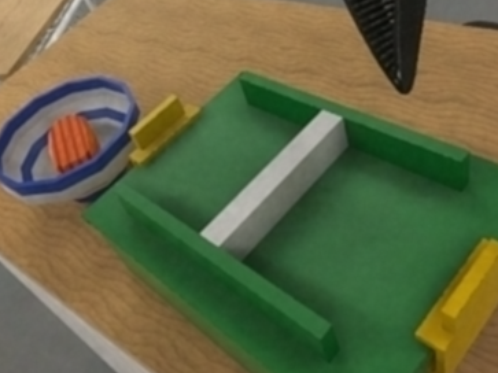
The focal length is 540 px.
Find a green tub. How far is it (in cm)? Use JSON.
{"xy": [415, 262], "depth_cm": 24.9}
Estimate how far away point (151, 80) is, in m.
0.53
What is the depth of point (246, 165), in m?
0.32
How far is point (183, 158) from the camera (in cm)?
34.3
